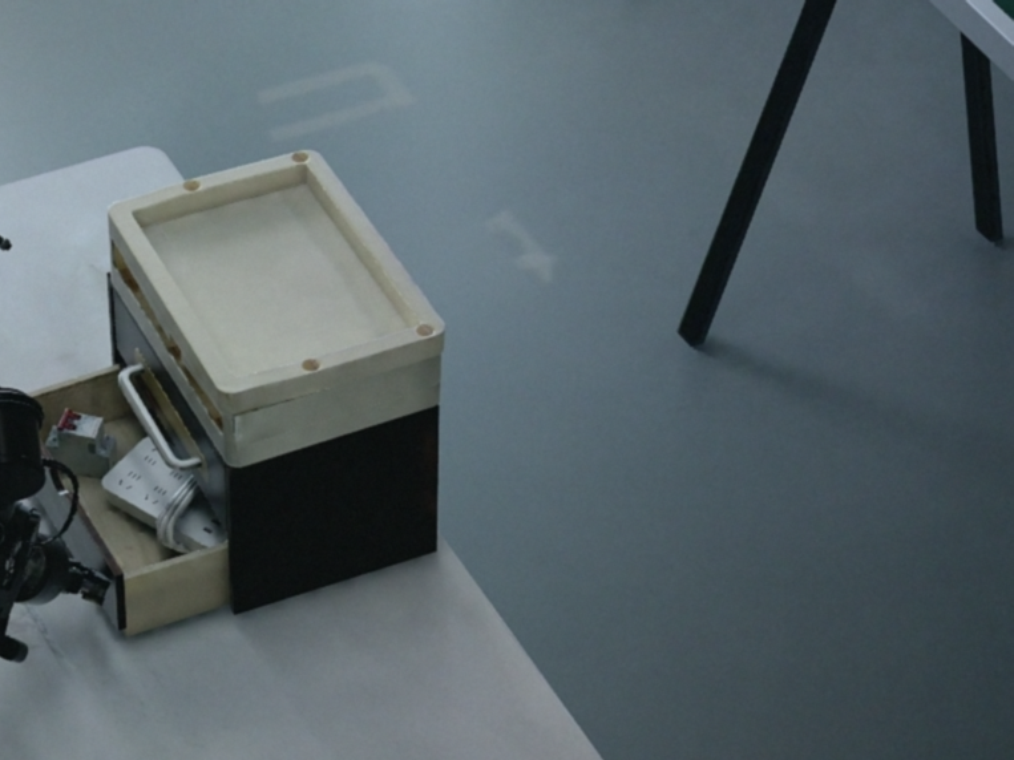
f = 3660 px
Prompt: Estimate the distance between the camera and the cream box at (316, 340).
Response: roughly 3.82 m

Prompt: would the cream box at (316, 340) be more than 0.4 m across
Response: nope

